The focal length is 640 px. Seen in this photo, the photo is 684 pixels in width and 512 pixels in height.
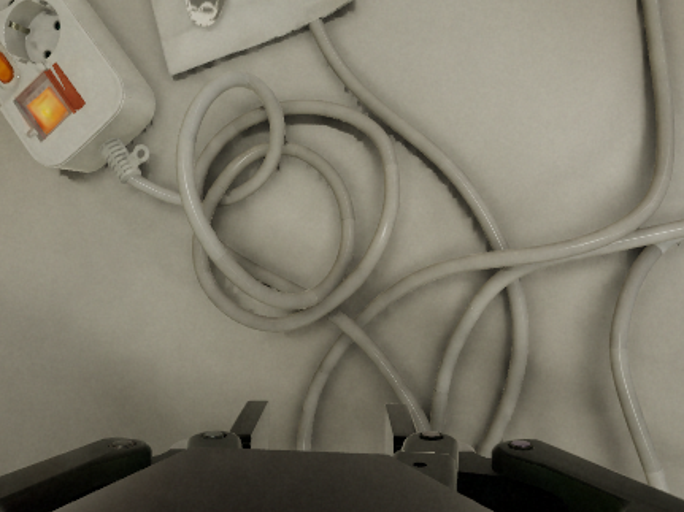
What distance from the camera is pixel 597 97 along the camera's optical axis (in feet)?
1.098

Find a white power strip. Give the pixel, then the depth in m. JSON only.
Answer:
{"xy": [32, 65], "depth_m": 0.374}

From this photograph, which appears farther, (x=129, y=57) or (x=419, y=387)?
(x=129, y=57)

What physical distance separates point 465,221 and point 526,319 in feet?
0.207

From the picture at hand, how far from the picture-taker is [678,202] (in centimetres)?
32.7

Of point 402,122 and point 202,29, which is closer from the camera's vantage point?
point 402,122

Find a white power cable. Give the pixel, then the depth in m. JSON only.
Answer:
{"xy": [514, 267], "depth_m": 0.316}

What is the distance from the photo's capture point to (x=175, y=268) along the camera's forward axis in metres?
0.400

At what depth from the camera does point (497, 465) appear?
0.131m

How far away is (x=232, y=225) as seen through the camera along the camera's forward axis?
1.276 ft

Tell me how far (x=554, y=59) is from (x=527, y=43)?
0.017 meters

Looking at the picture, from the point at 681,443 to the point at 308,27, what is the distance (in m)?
0.306

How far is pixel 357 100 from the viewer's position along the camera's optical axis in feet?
1.203

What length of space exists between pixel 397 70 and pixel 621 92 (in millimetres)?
120

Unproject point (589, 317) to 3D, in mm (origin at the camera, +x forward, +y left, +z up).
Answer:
(340, -132, -33)

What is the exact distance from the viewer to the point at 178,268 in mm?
399

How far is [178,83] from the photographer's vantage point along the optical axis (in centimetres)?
39.4

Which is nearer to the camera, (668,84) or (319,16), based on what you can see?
(668,84)

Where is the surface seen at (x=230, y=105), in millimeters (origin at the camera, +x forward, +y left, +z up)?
(386, 68, 92)
